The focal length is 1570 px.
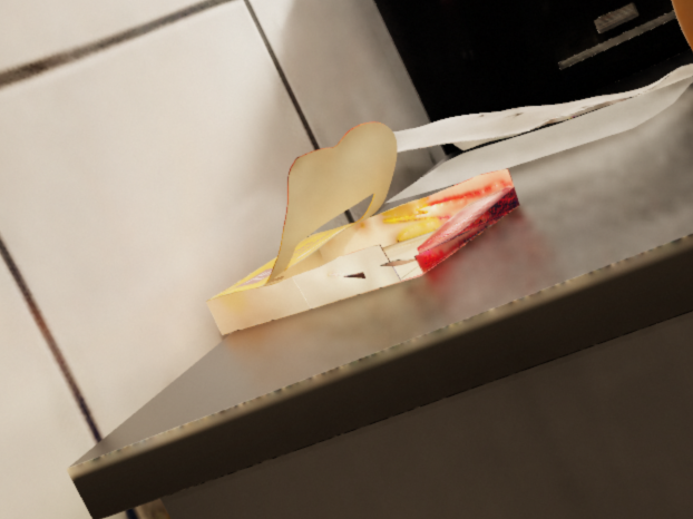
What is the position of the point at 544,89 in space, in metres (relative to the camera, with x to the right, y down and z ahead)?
(0.131, -0.112, 1.037)

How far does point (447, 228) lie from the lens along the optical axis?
70.1 centimetres

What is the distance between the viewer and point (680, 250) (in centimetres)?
51.7

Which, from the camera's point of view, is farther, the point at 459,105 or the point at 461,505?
the point at 459,105

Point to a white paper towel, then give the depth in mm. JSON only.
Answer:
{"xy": [479, 160], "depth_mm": 911}

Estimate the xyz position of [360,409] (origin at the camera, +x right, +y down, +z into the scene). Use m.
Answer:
(0.005, 0.055, 0.580)

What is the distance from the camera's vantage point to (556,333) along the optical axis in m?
0.542

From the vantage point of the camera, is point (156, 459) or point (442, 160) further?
point (442, 160)

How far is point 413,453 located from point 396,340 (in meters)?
0.058

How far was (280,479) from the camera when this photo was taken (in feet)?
2.081

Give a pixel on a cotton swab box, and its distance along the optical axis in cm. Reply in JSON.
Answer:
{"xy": [316, 277], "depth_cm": 71.8}

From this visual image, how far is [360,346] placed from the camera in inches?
23.33

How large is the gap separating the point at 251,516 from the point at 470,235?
0.529 ft

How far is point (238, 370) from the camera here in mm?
667

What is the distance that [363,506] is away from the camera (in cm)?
62.4

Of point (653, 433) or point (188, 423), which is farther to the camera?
point (188, 423)

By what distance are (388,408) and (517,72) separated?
1.664 ft

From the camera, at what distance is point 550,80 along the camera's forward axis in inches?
40.67

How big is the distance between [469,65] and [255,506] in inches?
19.06
